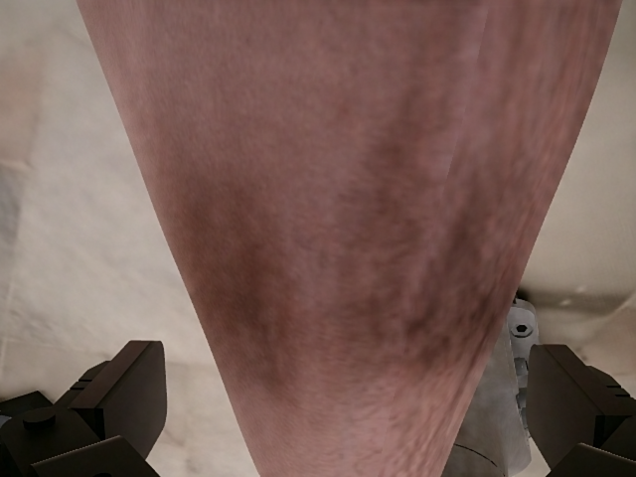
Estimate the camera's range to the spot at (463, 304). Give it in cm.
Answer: 11.0cm.
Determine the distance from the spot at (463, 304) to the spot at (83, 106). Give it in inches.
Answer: 16.0in.
